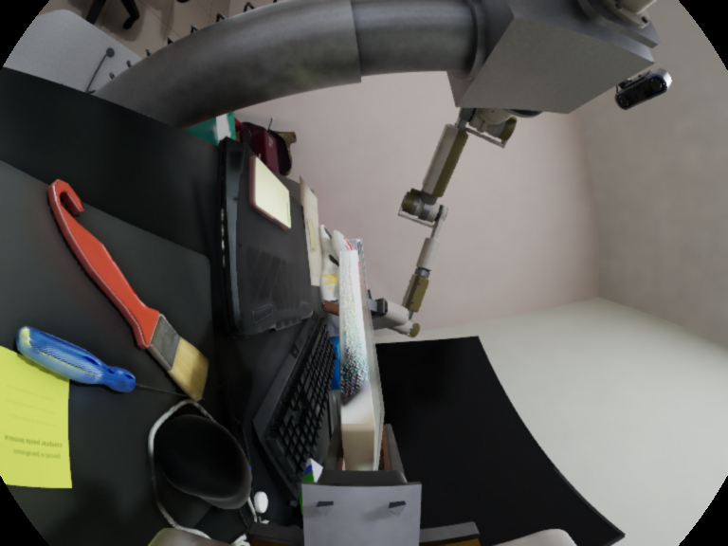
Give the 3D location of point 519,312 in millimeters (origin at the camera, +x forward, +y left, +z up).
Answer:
(1773, -1079, -272)

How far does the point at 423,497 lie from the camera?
0.401m

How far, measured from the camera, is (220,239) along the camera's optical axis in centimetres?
29.2

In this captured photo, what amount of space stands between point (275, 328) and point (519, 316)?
5.943 ft

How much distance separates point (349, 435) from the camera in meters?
0.110

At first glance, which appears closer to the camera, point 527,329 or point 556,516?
point 556,516

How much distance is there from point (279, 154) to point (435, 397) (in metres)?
1.441

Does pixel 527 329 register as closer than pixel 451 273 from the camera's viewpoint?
Yes

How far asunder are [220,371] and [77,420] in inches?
7.03

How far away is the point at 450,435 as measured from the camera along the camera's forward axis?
1.879ft

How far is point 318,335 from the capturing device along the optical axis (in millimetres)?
606

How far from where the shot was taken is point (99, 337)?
119 millimetres

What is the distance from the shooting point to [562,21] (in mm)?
183

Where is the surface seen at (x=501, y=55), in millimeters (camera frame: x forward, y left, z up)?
(270, -181, 286)

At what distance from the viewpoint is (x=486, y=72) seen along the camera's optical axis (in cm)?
31.9

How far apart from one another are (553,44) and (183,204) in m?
0.467

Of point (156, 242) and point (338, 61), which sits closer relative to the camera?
point (156, 242)
